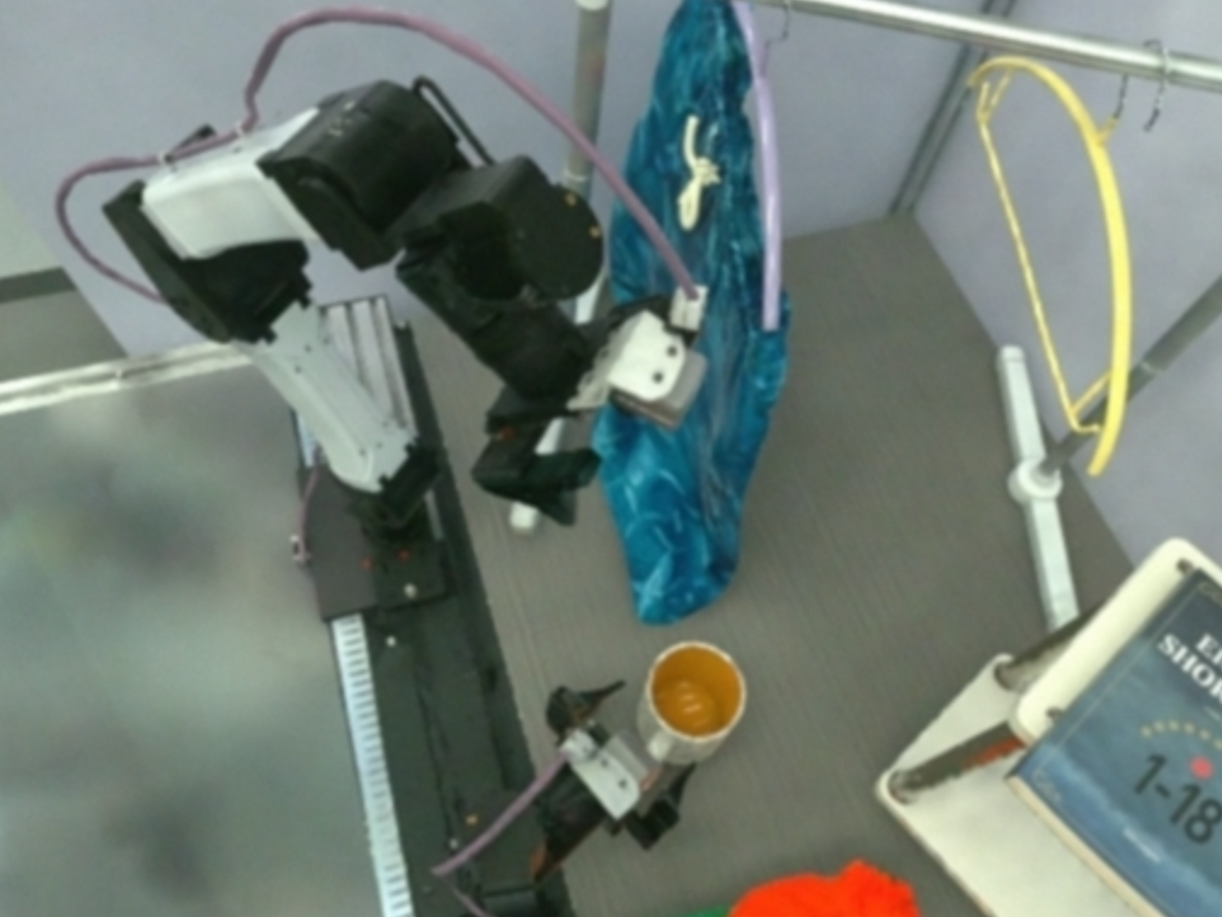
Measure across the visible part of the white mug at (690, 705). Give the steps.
True span ≈ 9.8 cm
Edge pixels: (637, 705), (743, 705)
Span in pixels = 743 - 637 = 106 px
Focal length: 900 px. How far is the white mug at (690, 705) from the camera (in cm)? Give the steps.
Depth = focal length · true span / span in pixels = 900 · 9.8 / 106 = 83.2 cm
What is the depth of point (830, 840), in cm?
86.5
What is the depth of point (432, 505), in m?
1.001
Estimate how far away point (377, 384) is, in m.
1.070
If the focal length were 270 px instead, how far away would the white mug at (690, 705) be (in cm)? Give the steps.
Depth = focal length · true span / span in pixels = 270 · 9.8 / 106 = 25.0 cm
